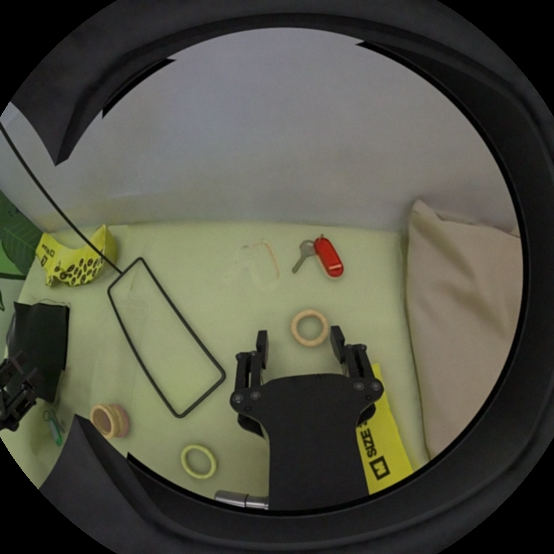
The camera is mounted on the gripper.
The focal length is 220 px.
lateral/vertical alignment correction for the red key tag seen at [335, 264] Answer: Translate 47 mm to the right and 34 mm up.
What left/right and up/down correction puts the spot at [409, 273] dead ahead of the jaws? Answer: Move the gripper 131 mm to the right and 34 mm up.
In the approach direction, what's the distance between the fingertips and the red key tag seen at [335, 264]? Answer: Roughly 86 mm ahead of the tips.
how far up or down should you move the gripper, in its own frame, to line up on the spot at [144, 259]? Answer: The TCP, moving up or down in the tool frame to center on the spot at [144, 259], needs to go 35 mm up.
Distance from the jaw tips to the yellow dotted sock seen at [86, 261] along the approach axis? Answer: Approximately 104 mm.
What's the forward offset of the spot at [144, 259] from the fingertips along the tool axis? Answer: Roughly 104 mm.
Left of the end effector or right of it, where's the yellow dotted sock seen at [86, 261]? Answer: Pretty sure it's left.
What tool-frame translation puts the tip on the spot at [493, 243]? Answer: 256 mm to the right, 85 mm up and 39 mm forward in the gripper frame.
